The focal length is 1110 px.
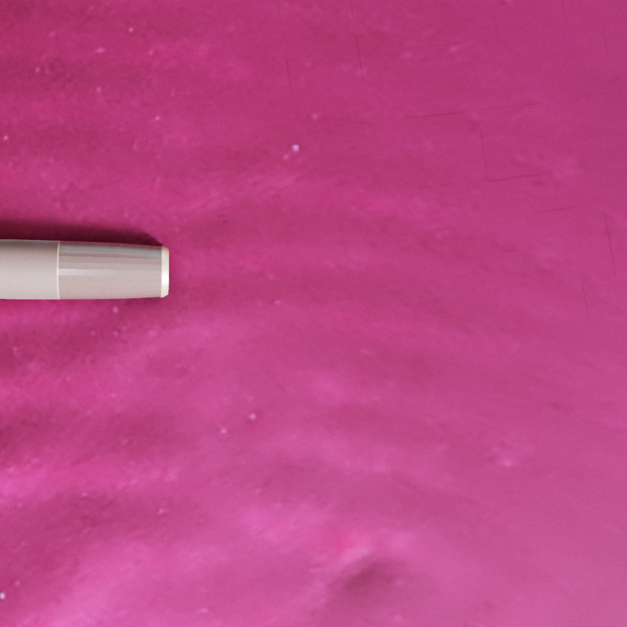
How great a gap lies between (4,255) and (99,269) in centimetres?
2.6

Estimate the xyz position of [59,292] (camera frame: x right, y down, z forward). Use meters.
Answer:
(-0.072, -0.006, 0.313)

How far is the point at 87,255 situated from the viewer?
312 mm

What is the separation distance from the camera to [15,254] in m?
0.309

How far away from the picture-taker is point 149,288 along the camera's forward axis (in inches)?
12.46

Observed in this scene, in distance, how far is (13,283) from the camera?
30.9 centimetres

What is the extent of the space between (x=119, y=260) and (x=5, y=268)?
31 mm

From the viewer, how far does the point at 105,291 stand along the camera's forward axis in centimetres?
31.5

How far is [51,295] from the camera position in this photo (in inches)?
12.36

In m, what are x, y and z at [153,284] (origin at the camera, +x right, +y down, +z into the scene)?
(-0.045, -0.008, 0.316)

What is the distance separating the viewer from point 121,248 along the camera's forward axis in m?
0.316

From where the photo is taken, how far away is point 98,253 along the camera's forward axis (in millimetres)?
313

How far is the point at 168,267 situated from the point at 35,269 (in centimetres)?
3.7

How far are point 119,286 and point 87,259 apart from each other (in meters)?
0.012

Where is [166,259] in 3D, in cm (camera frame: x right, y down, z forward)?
(-4.2, -1.5, 31.7)

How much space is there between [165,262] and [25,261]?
0.039 metres

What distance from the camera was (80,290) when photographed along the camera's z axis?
1.028ft
